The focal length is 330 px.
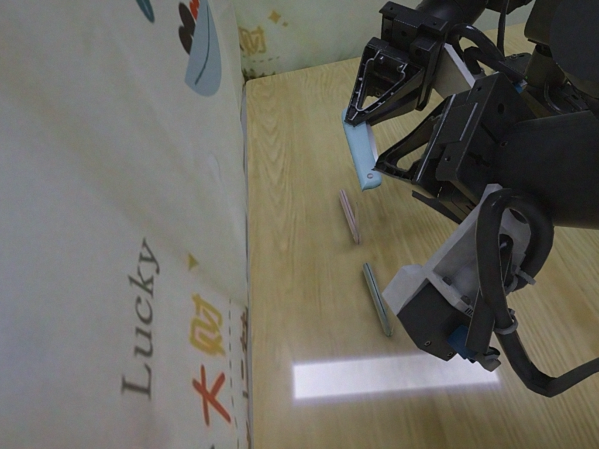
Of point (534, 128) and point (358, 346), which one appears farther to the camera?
point (358, 346)

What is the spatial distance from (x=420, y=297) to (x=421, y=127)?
0.113 metres

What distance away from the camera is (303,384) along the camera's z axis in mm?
364

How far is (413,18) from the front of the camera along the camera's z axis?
0.952 feet

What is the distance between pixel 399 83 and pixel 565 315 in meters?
0.314

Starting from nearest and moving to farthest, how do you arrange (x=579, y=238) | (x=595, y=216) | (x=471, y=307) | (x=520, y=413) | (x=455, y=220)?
(x=595, y=216), (x=471, y=307), (x=455, y=220), (x=520, y=413), (x=579, y=238)

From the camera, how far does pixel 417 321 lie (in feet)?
0.596

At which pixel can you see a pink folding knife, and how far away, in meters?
(355,224), 0.440 meters

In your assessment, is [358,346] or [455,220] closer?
[455,220]

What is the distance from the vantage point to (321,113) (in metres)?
0.650

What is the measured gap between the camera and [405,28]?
0.962ft

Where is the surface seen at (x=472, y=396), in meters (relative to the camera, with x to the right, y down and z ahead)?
(0.175, 0.173, 0.337)

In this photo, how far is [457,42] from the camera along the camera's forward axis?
31.6 cm

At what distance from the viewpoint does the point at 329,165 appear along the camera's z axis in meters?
0.561

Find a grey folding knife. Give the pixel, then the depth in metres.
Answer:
(388, 314), 0.358 metres

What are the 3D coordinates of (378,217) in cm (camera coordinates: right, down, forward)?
(11.4, -1.1, 48.4)

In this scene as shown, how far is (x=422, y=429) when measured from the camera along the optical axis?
1.069 feet

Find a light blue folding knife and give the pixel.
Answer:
[365,151]

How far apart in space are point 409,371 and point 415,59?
12.33 inches

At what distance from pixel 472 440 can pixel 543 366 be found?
4.29 inches
